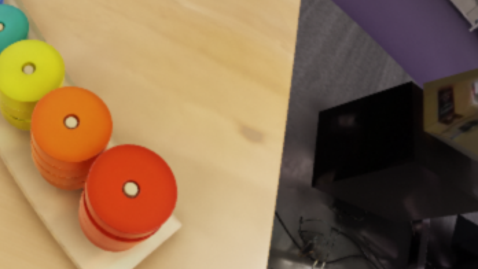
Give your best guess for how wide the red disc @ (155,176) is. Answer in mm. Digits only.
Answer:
37
